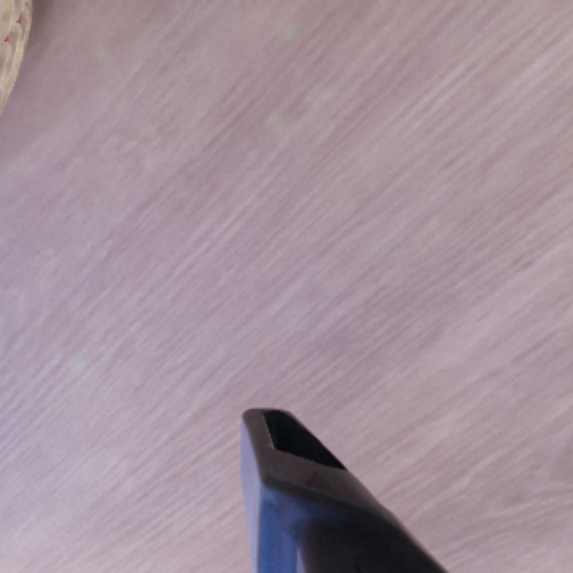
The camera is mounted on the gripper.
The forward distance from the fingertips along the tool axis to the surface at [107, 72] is 0.205 metres.
